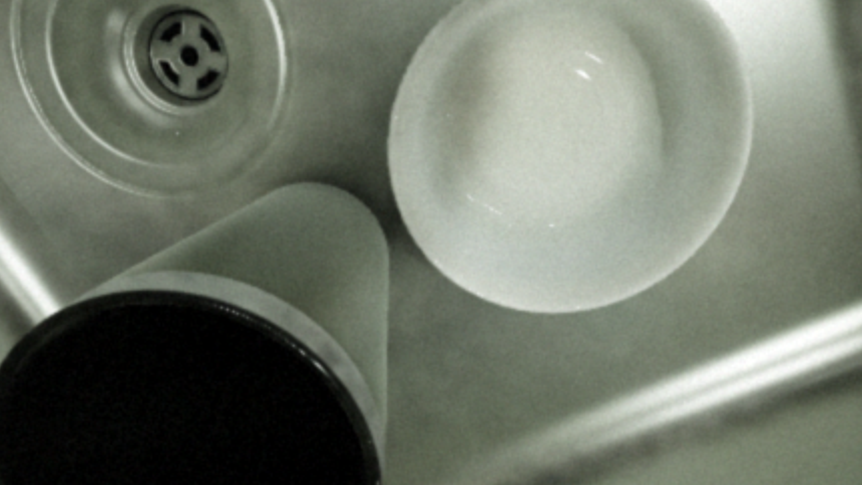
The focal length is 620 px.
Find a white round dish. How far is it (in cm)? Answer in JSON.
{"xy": [624, 151], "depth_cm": 24.8}
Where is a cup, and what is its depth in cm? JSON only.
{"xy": [233, 353], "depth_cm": 24.2}
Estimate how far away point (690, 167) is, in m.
0.225
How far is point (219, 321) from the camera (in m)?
0.246
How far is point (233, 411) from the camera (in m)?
0.217
